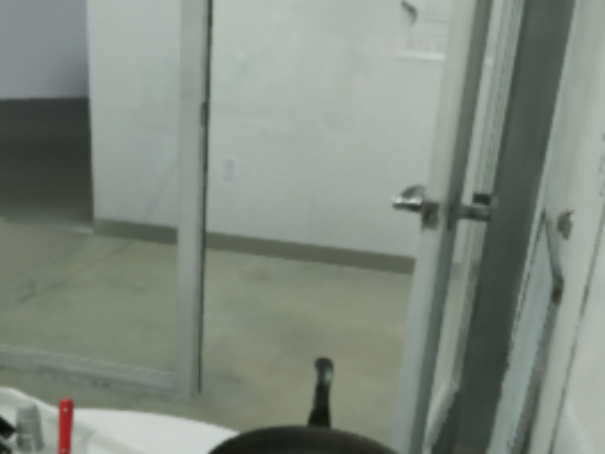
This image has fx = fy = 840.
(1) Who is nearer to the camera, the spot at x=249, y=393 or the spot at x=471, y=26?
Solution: the spot at x=471, y=26
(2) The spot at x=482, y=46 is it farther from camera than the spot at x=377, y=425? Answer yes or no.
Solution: no
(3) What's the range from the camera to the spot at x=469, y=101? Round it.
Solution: 5 feet
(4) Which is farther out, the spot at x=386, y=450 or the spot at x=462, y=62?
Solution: the spot at x=462, y=62
